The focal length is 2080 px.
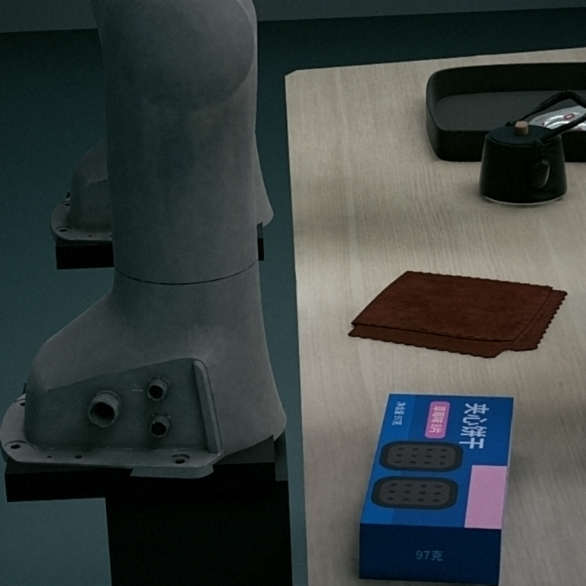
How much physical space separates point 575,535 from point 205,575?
302mm

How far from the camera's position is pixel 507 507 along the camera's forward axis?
1.524m

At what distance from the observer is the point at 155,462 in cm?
155.9

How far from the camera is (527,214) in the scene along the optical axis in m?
2.126

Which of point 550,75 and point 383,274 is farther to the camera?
point 550,75

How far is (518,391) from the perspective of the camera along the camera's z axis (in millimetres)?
1715

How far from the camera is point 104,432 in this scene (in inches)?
62.07

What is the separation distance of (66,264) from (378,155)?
1.502 ft

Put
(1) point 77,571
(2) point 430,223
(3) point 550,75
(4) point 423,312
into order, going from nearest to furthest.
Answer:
(4) point 423,312 → (2) point 430,223 → (3) point 550,75 → (1) point 77,571

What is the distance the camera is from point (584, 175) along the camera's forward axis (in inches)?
88.20

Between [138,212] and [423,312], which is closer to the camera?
[138,212]

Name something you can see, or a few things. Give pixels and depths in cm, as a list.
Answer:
- brown folded cloth (474, 349): 179.5 cm
- blue cookie box (439, 517): 141.5 cm
- black teapot (525, 164): 213.9 cm

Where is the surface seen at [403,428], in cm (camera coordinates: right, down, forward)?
(8.2, 10.1, 155.1)

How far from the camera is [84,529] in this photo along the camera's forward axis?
3.388 m

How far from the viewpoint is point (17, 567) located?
3.277m

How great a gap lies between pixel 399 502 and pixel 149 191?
292 mm

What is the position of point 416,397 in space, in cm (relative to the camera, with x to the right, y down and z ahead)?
(9.5, 8.1, 160.1)

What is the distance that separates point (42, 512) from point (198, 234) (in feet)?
6.561
